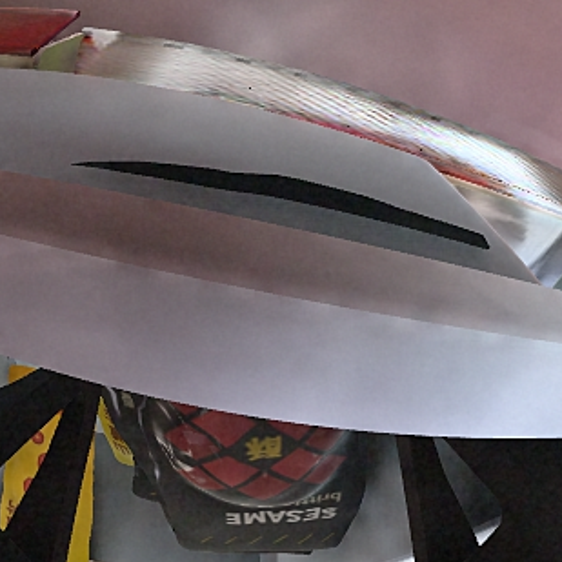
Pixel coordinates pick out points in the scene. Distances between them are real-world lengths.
Straight-line distance, the spot at <2, 160> to the spot at <271, 330>: 6 centimeters.
Measured point to point, the spot at <44, 384> and the spot at <148, 530> are 27 centimeters apart.
Measured from the camera, the spot at <546, 390> is 3 centimeters away.
From the camera's viewpoint, the closer of the spot at <246, 457> and the spot at <44, 384> is the spot at <44, 384>.
Measured from the camera, the spot at <271, 330> is 3 centimeters away.
From the viewpoint of this photo, the spot at <148, 530> is 28 centimeters away.
The distance of the spot at <246, 457> from the spot at <93, 550> is about 24 centimeters.
The estimated depth of the spot at <2, 160> from the camera is 6 centimeters.
